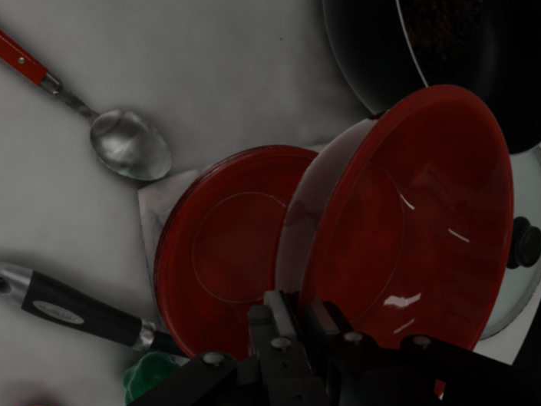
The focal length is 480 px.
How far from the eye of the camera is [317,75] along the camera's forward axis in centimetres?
38.0

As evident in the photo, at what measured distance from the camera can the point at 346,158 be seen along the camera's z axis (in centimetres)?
16.3

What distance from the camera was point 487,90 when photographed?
1.499 ft

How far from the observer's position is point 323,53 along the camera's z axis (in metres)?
0.380

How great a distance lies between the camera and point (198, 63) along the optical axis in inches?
13.25

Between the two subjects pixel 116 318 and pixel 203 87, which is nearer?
pixel 116 318

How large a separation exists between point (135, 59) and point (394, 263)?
219 millimetres

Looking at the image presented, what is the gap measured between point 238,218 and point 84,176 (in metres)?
0.115

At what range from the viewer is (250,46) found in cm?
35.2

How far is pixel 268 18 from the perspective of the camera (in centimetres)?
35.5

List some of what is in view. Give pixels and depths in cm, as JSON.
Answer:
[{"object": "black serving spoon", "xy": [35, 285], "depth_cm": 28.7}]

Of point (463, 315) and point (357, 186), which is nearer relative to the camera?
point (357, 186)

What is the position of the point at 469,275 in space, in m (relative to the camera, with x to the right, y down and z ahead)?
(0.115, 0.041, 0.257)

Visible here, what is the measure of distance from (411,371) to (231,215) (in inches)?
9.96

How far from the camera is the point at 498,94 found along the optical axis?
0.451m

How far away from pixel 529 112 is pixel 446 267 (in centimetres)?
23.9

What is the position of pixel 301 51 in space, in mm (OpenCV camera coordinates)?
(27, -122, 371)
